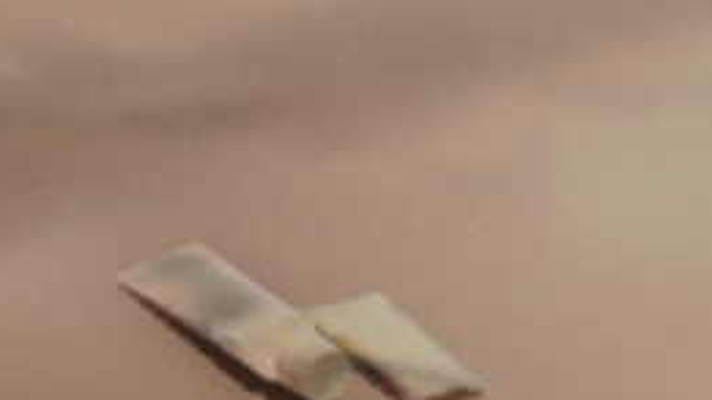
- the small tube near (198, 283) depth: 690 mm
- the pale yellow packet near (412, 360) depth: 681 mm
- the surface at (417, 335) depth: 687 mm
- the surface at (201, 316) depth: 682 mm
